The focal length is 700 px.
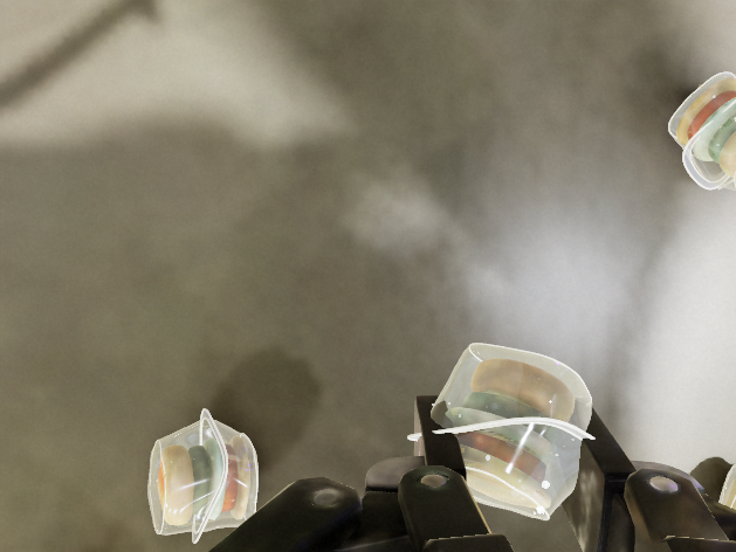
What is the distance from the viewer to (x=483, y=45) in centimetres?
25.0

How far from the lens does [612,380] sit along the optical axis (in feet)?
0.83

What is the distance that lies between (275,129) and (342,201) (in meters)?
0.04

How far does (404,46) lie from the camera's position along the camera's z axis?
0.821 ft

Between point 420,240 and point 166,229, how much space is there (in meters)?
0.09

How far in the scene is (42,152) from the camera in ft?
0.82

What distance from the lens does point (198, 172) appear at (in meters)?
0.25

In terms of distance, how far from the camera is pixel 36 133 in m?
0.25

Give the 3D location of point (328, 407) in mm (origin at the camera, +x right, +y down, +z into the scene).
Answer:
(-14, 47, 253)

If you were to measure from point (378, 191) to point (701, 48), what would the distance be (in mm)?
126

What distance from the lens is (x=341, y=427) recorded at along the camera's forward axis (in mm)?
254

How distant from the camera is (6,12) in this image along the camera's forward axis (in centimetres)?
25.0

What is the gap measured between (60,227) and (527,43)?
179 millimetres

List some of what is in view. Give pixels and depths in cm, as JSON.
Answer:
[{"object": "clear plastic container", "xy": [502, 402], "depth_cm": 14.3}]

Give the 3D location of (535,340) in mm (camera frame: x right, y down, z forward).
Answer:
(60, 23, 253)
